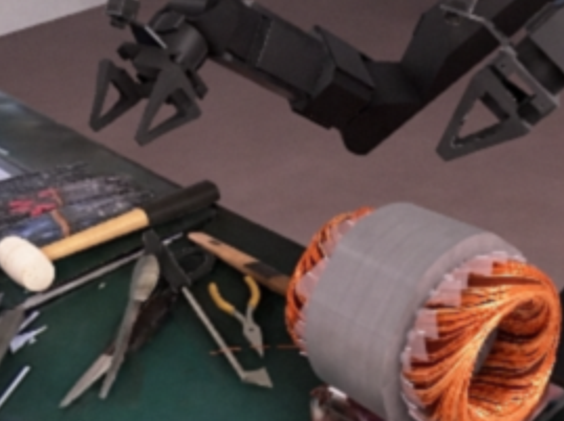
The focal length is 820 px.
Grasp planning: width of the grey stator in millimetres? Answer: 186
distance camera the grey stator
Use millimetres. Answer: 508
